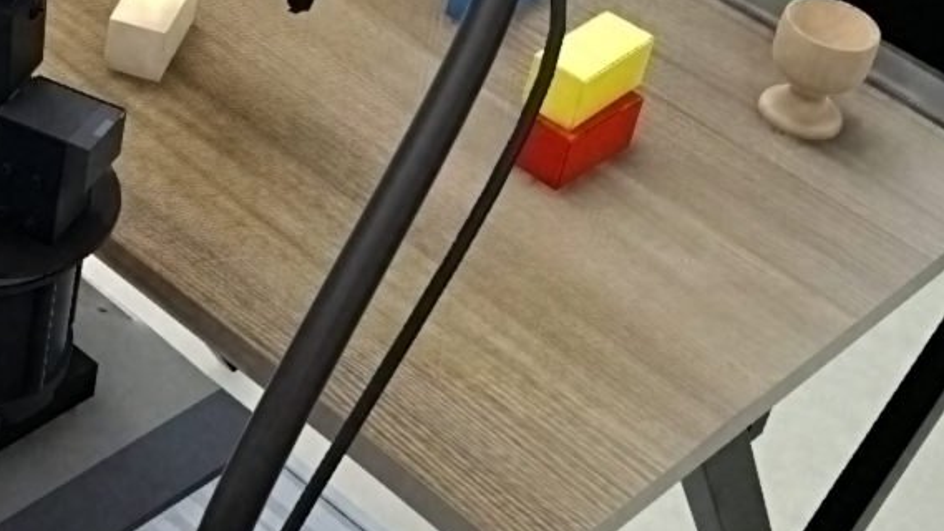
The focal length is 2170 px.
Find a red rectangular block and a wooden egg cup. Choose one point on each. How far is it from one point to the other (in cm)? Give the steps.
Red rectangular block: at (556, 165), depth ≈ 101.7 cm
Wooden egg cup: at (845, 50), depth ≈ 105.1 cm
Difference in the image plane ≈ 15.5 cm
Depth difference = 105.1 - 101.7 = 3.4 cm
Total distance = √(difference in the image plane² + depth difference²) = √(15.5² + 3.4²) = 15.9 cm
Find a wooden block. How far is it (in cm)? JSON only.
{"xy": [136, 25], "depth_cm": 103.8}
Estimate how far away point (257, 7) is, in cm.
111.8
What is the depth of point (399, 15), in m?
1.130
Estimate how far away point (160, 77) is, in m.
1.052
